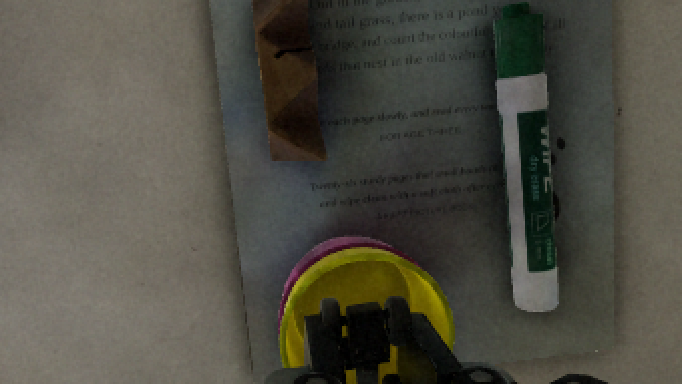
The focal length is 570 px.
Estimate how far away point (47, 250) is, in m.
0.240
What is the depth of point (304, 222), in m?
0.231
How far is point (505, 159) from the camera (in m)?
0.222
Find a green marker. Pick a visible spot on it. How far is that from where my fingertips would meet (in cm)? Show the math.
Where the fingertips would meet: pixel (362, 346), depth: about 16.6 cm
Green marker: pixel (518, 165), depth: about 21.8 cm
Ahead = object depth - fingertip depth = 21.8 - 16.6 = 5.2 cm
Right of the fingertips: about 6.6 cm
Down from the fingertips: about -5.5 cm
Distance = sqrt(ahead^2 + right^2 + down^2) = sqrt(5.2^2 + 6.6^2 + (-5.5)^2) = 10.0 cm
